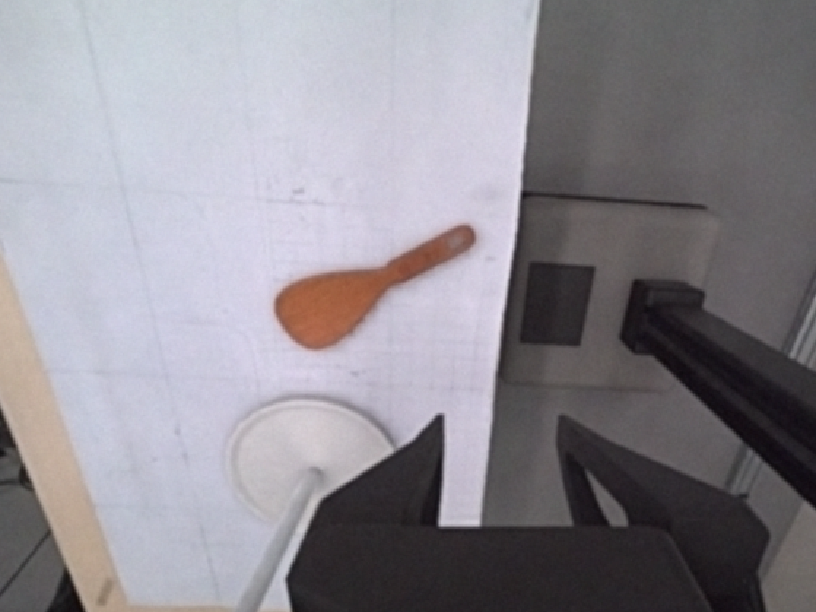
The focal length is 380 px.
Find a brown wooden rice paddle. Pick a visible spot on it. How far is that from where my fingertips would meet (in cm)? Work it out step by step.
Where the fingertips would meet: pixel (501, 429), depth: about 15.4 cm
Brown wooden rice paddle: pixel (326, 295), depth: about 39.3 cm
Forward = object depth - fingertip depth = 39.3 - 15.4 = 23.9 cm
Right of the fingertips: about -15.7 cm
Down from the fingertips: about -6.6 cm
Straight-line distance = sqrt(forward^2 + right^2 + down^2) = sqrt(23.9^2 + (-15.7)^2 + (-6.6)^2) = 29.3 cm
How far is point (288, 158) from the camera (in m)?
0.352
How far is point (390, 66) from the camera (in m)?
0.329
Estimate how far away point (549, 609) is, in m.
0.061
